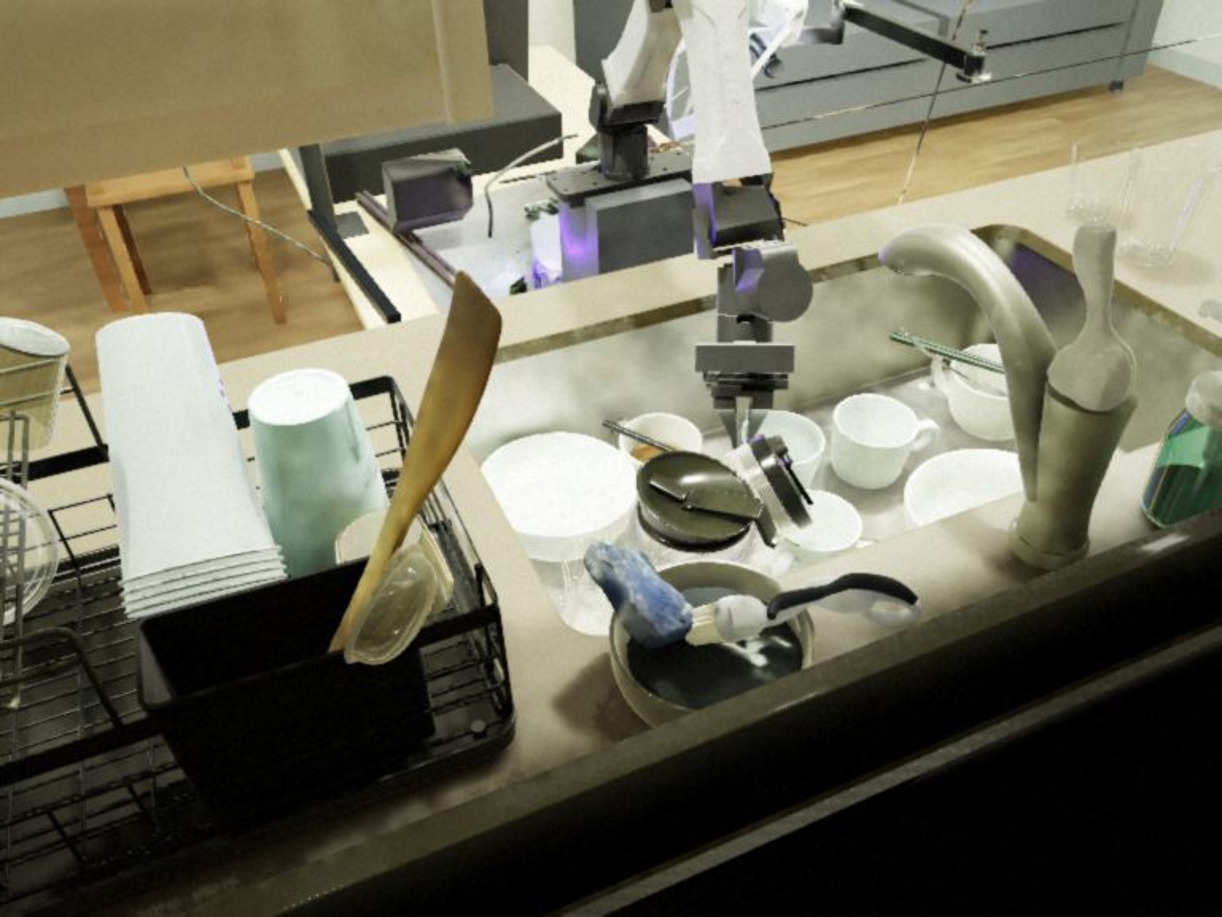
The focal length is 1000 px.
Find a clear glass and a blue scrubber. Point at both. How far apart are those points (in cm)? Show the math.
Clear glass: at (1167, 214), depth ≈ 103.8 cm
Blue scrubber: at (672, 621), depth ≈ 61.9 cm
Offset across the image ≈ 64.8 cm
Depth offset = 103.8 − 61.9 = 41.9 cm
Distance = √(offset across the image² + depth offset²) = √(64.8² + 41.9²) = 77.2 cm
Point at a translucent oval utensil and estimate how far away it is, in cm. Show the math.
Position in the image: (384, 616)
Opposite edges: (365, 663), (426, 557)
Apparent size = √((426 − 365)² + (663 − 557)²) = 122 px
Physical size ≈ 6.1 cm
Distance = focal length × physical size / apparent size = 1000 × 6.1 / 122 = 50.0 cm
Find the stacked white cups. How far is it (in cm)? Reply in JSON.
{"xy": [186, 460], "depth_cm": 62.6}
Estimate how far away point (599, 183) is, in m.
1.278
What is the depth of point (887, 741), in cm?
58.8
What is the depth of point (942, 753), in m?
0.621
